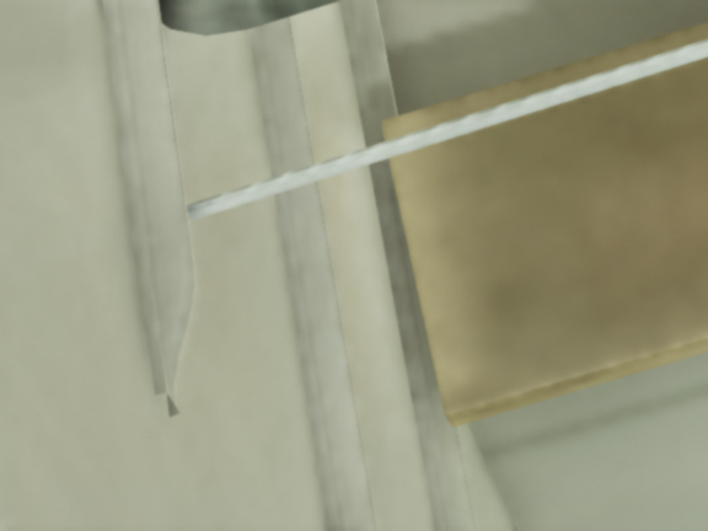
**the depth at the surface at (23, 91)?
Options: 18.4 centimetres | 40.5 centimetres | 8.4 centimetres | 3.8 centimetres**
40.5 centimetres

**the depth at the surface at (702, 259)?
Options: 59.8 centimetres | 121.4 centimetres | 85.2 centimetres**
59.8 centimetres

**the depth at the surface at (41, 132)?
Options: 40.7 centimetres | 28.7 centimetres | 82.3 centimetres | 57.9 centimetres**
40.7 centimetres

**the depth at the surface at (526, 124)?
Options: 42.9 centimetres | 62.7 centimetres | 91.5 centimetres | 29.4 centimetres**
62.7 centimetres

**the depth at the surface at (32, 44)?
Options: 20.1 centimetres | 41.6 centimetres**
41.6 centimetres

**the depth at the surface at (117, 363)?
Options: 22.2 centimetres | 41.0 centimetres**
41.0 centimetres

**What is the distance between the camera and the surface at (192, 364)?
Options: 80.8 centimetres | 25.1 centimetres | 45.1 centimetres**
45.1 centimetres

